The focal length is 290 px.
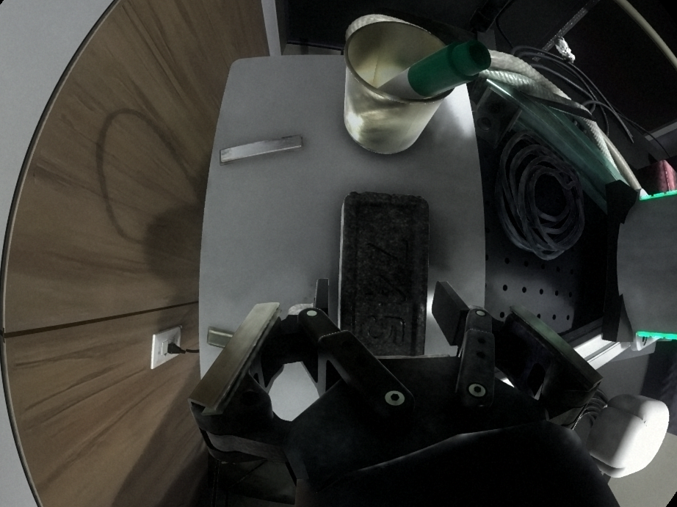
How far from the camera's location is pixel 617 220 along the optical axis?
20.2 centimetres

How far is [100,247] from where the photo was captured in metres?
0.328

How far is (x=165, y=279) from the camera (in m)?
0.560

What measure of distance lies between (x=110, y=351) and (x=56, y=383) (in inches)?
5.54

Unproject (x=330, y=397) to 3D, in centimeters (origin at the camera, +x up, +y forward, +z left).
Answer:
(-4.3, 7.8, 0.2)

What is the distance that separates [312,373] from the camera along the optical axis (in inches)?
4.48

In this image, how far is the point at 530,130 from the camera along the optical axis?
237mm

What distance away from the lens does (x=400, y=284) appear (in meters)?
0.157

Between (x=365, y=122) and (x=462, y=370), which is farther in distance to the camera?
(x=365, y=122)

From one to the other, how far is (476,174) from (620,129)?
0.432 metres

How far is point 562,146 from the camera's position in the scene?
0.739ft

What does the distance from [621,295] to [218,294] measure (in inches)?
14.33

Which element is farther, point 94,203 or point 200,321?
point 94,203

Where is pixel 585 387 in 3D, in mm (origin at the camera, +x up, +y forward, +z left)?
(-46, 67, -87)

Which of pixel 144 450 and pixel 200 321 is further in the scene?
pixel 144 450

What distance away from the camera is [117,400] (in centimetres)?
37.6

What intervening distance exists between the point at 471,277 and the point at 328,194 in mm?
114
